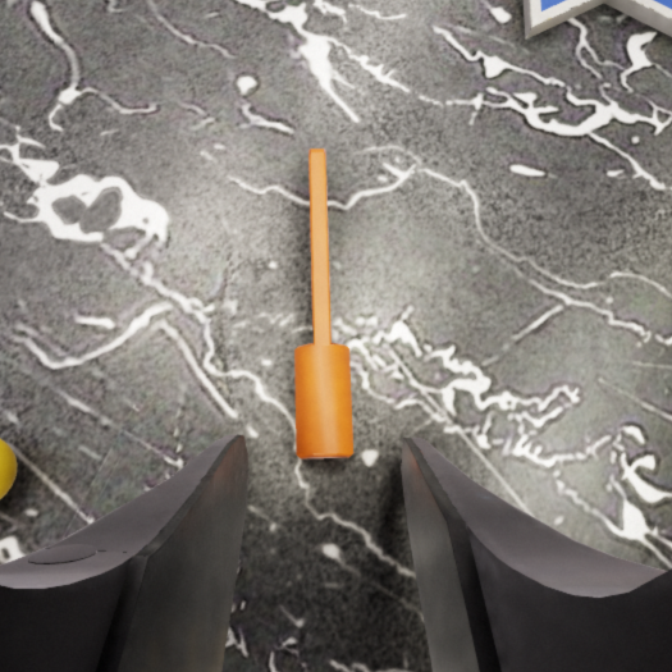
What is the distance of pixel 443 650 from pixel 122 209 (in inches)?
5.79

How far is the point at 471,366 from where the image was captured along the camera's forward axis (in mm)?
166

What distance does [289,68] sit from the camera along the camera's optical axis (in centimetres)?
18.7

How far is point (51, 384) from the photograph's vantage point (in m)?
0.16

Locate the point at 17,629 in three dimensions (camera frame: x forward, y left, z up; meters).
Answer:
(0.047, 0.027, -0.025)

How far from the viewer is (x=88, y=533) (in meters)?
0.09

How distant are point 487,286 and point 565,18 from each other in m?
0.10

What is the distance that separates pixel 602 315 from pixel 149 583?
148 mm

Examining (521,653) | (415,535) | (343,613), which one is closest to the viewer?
(521,653)

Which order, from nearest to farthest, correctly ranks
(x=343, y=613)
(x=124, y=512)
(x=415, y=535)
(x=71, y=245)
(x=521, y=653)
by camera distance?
(x=521, y=653), (x=124, y=512), (x=415, y=535), (x=343, y=613), (x=71, y=245)

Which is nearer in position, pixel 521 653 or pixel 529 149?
pixel 521 653

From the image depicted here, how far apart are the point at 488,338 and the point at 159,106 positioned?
0.13 m

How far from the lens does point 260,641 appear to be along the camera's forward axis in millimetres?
148

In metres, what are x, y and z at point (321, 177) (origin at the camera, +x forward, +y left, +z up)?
(0.162, 0.004, 0.046)

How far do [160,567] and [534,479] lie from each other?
0.373 ft

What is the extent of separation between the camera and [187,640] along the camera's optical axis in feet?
0.30

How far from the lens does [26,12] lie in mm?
189

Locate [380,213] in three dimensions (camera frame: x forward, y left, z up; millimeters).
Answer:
(177, -14, 38)

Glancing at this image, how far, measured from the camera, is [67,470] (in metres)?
0.16

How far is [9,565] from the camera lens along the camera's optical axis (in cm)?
7.1

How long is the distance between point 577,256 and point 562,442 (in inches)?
2.24

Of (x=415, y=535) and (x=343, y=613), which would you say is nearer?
(x=415, y=535)

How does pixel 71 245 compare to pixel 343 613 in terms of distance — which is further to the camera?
pixel 71 245
